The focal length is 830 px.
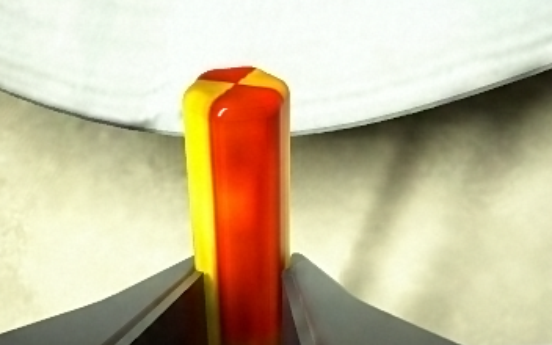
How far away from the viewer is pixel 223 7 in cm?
19.3

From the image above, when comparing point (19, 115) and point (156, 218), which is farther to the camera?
point (19, 115)

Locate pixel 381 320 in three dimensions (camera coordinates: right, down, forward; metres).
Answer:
(0.008, 0.011, 0.063)

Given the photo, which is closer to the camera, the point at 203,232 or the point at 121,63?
the point at 203,232

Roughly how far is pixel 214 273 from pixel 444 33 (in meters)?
0.103

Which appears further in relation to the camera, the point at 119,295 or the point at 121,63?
the point at 121,63

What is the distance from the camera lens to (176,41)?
0.193 metres

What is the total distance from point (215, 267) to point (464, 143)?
14.1cm

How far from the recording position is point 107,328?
0.061m

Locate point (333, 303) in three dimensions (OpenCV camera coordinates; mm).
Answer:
(5, 11, 71)

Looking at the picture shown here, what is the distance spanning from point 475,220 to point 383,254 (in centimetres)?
2.5

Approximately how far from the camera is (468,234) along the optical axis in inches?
8.29

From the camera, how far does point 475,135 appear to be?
0.719ft

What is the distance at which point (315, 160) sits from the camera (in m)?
0.232

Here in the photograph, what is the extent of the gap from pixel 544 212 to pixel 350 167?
53 mm

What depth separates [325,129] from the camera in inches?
6.96

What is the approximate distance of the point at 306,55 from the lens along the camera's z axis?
0.183 m
